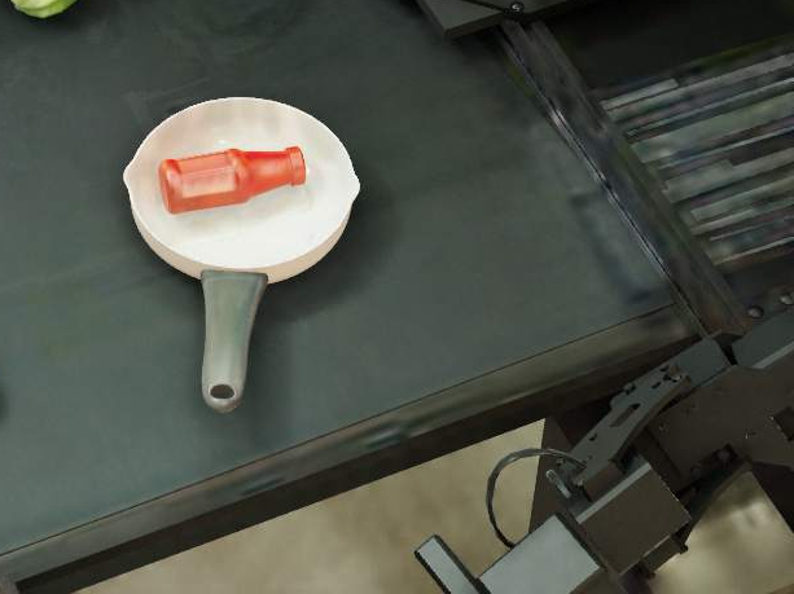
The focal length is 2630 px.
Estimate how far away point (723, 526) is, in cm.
143.5
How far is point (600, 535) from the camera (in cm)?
94.7
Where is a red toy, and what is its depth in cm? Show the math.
Position in the image: (211, 190)
Opposite edges: (160, 188), (305, 165)
Size in pixels = √((305 − 160)² + (188 − 165)²) = 147 px
Actual size ≈ 7.7 cm
Depth = focal length × actual size ÷ size in pixels = 2630 × 7.7 ÷ 147 = 137.8 cm
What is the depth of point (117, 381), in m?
1.31
